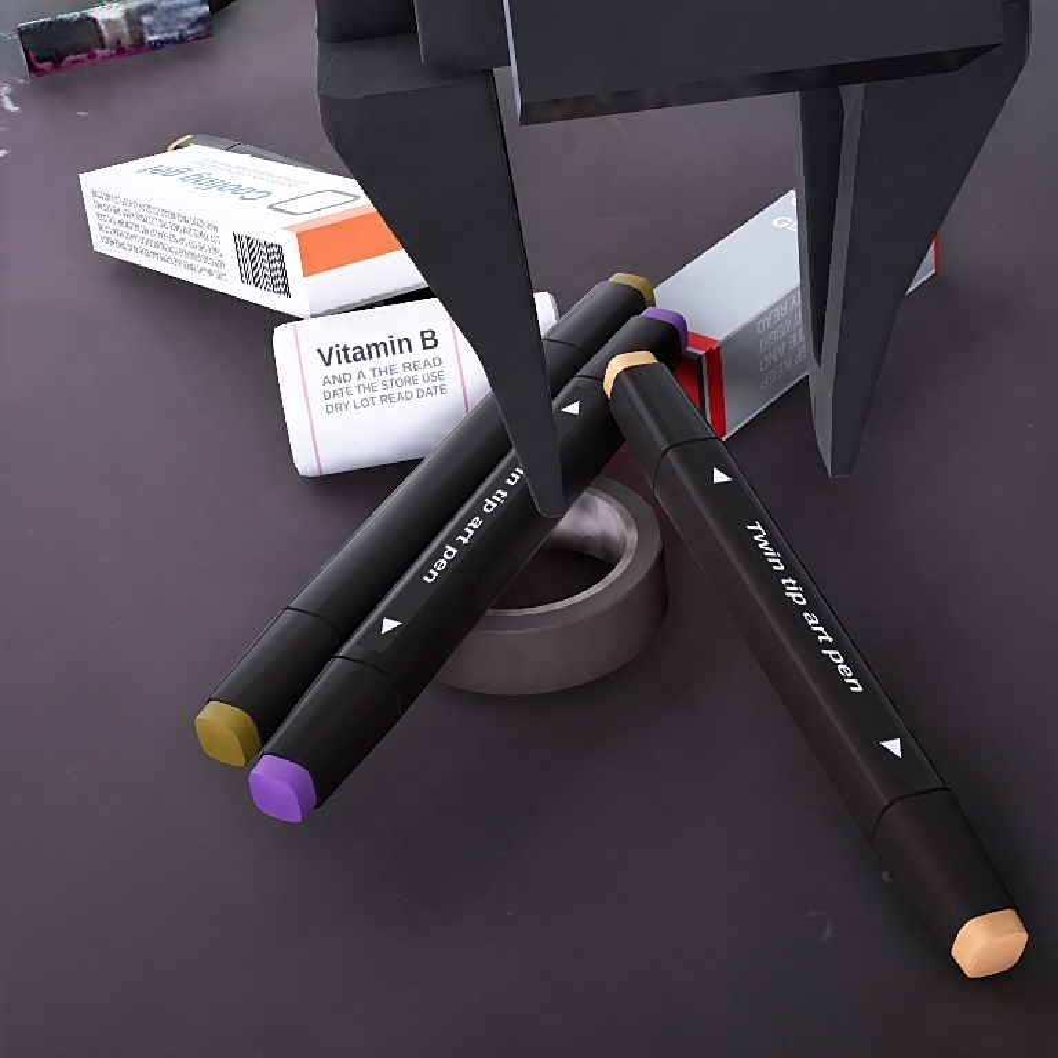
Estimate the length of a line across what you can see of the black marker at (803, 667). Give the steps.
Physical size ≈ 1.7 cm
Edge pixels: (772, 687), (851, 638)
Size in the image = √((851 − 772)² + (687 − 638)²) = 93 px
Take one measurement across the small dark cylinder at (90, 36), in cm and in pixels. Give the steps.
Physical size ≈ 5.8 cm
Edge pixels: (20, 53), (209, 9)
Size in the image = √((209 − 20)² + (53 − 9)²) = 194 px
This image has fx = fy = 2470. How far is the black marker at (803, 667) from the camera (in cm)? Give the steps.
Distance = focal length × physical size ÷ size in the image = 2470 × 1.7 ÷ 93 = 45.2 cm
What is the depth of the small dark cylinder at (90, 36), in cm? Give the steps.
Distance = focal length × physical size ÷ size in the image = 2470 × 5.8 ÷ 194 = 73.8 cm
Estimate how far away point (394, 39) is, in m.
0.301
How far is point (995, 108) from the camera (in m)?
0.295
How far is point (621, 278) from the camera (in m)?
0.533
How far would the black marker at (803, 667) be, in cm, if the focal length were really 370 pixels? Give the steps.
Distance = focal length × physical size ÷ size in the image = 370 × 1.7 ÷ 93 = 6.8 cm
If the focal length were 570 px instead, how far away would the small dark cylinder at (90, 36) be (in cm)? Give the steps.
Distance = focal length × physical size ÷ size in the image = 570 × 5.8 ÷ 194 = 17.0 cm
